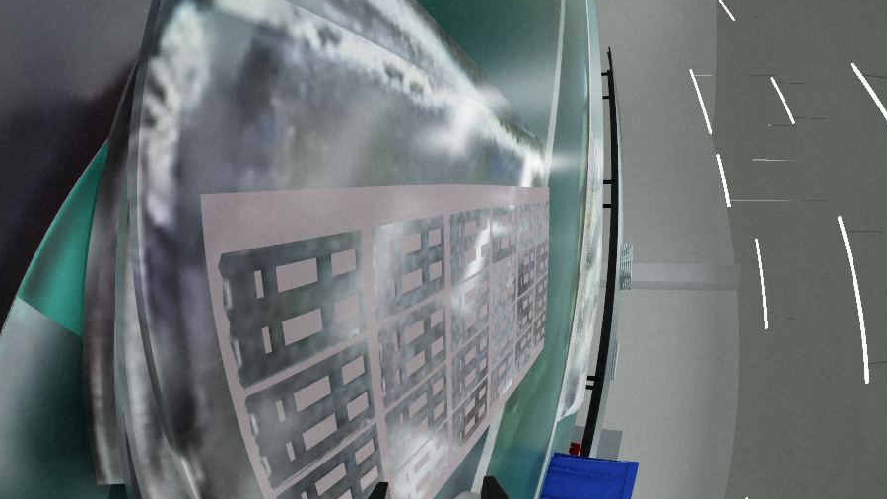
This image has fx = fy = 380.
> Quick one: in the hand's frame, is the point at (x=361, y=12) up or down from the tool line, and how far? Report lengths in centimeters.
up: 15.9
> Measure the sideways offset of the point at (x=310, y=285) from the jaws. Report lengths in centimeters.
left: 3.8
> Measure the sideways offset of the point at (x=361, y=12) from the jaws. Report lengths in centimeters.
left: 3.3
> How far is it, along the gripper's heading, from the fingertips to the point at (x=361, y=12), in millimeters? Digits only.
94
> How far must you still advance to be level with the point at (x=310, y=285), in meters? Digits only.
0.029
